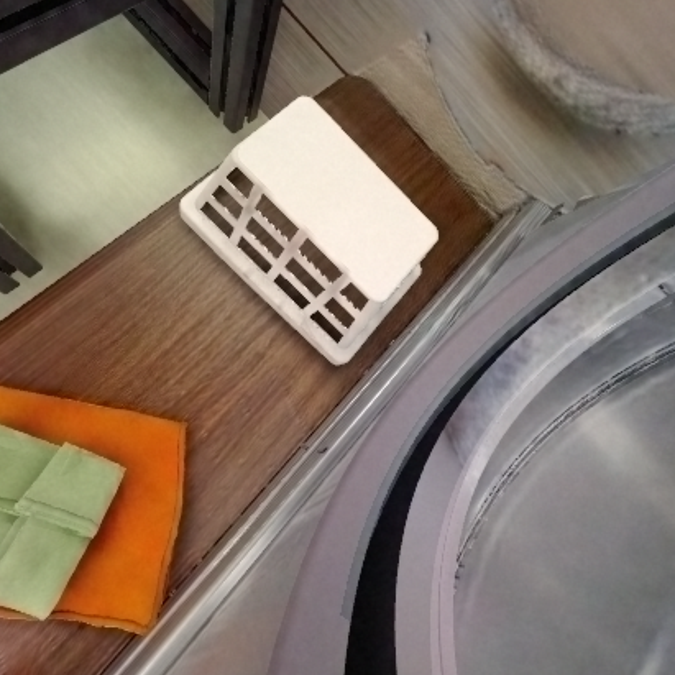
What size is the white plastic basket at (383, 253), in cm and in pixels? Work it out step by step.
Physical size: about 13.2 cm
Opposite edges: (234, 146), (393, 305)
Apparent size = sqrt((393 - 234)^2 + (305 - 146)^2) = 225 px
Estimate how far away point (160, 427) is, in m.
0.207
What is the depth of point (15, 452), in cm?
17.6
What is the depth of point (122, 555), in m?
0.189
